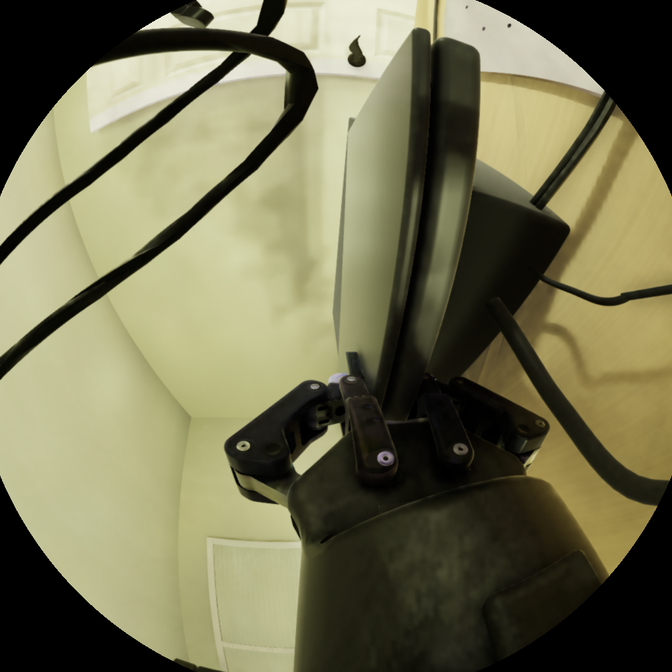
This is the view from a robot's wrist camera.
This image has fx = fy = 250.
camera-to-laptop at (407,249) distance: 7 cm
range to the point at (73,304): 3 cm
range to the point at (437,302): 8 cm
